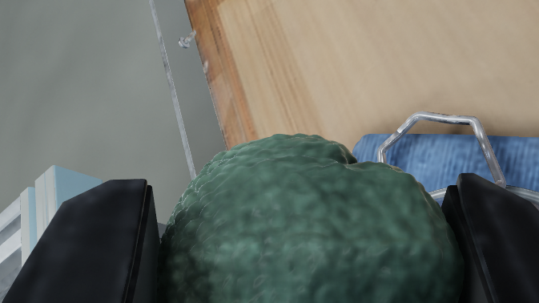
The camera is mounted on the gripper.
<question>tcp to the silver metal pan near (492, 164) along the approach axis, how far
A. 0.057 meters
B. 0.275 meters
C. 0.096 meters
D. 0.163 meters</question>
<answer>A.</answer>
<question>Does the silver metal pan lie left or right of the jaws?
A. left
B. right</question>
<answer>B.</answer>
